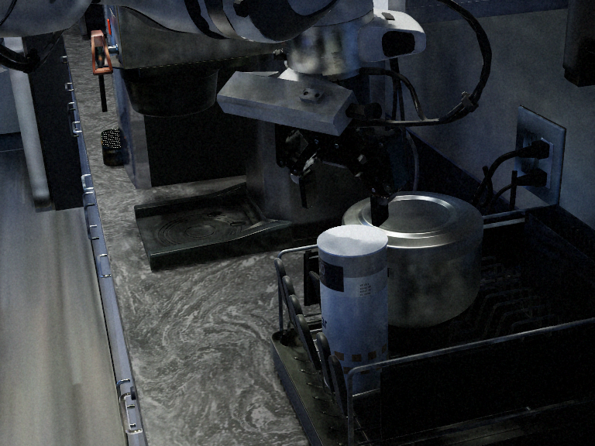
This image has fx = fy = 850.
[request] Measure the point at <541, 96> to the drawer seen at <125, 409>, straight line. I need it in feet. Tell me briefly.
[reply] Best guess: 2.5 ft.
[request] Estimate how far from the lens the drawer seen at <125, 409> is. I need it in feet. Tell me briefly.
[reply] Depth: 4.1 ft.
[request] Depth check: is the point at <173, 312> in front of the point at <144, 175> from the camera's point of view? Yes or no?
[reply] yes
